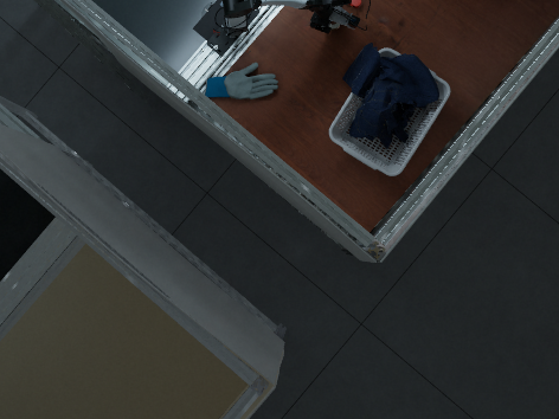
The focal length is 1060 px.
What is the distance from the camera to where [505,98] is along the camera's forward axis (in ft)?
8.085

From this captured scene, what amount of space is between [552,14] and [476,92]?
0.354 meters

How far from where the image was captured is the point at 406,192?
11.517 ft

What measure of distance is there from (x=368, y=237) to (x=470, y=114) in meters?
1.149

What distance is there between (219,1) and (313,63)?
0.373 m

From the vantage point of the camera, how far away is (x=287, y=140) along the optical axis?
3.478 metres

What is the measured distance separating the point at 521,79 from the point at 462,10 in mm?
1075

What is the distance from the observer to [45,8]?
260.6 cm

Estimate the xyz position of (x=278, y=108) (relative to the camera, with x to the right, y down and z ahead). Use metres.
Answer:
(-0.002, -0.332, 3.482)

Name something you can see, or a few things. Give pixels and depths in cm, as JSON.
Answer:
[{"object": "blue trousers", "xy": [378, 83], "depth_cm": 335.0}, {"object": "white plastic basket", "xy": [334, 134], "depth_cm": 339.0}, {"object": "grey glove", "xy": [213, 88], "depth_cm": 347.8}]

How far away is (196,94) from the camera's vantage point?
98.15 inches

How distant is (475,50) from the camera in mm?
3473

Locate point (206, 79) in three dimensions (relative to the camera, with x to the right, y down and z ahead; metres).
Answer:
(-0.239, -0.427, 3.481)

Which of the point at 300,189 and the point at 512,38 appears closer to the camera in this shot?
the point at 300,189

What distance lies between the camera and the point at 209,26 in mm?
3493

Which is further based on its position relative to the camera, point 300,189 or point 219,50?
point 219,50

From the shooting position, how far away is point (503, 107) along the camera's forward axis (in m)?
2.518
